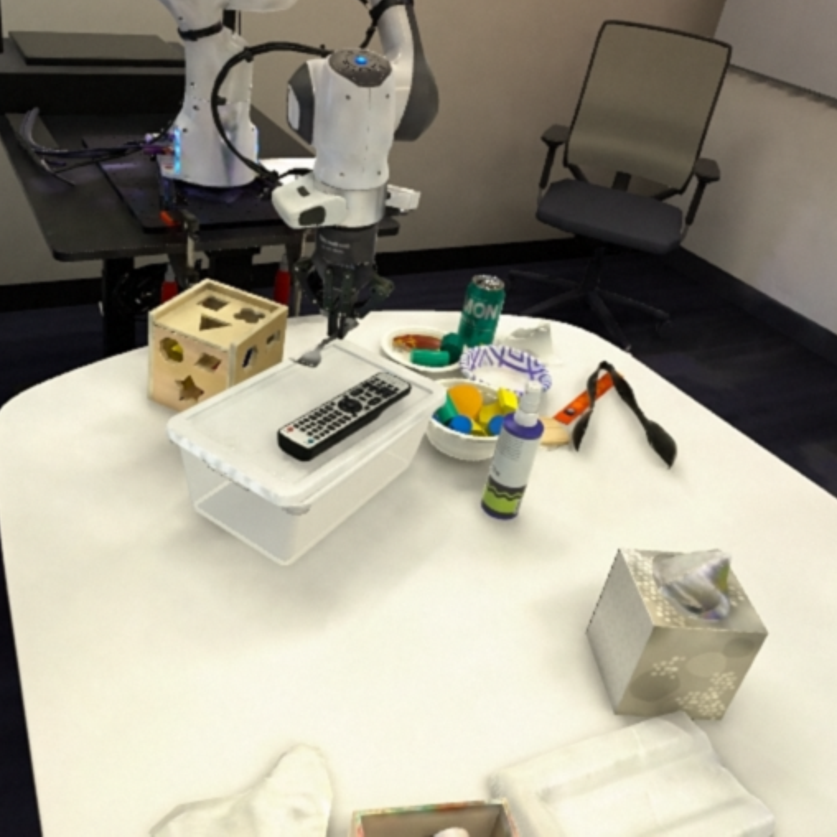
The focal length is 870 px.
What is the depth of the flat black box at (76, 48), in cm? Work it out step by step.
Actual size ≈ 35.4 cm
Opposite edges: (14, 48), (175, 50)
Size in the image = √((175 − 14)² + (50 − 48)²) = 161 px
Depth = focal length × actual size / size in the image = 870 × 35.4 / 161 = 191.3 cm
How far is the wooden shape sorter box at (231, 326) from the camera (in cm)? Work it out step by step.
Actual size ≈ 20.5 cm
Opposite edges: (148, 368), (279, 303)
Size in the image = √((279 − 148)² + (368 − 303)²) = 146 px
Depth = focal length × actual size / size in the image = 870 × 20.5 / 146 = 122.2 cm
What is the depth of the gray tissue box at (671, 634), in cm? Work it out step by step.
Actual size ≈ 19.6 cm
Opposite edges: (584, 634), (769, 634)
Size in the image = 769 − 584 = 185 px
Depth = focal length × actual size / size in the image = 870 × 19.6 / 185 = 92.2 cm
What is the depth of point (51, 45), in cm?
193.1
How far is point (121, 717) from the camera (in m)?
0.810
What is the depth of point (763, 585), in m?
1.092
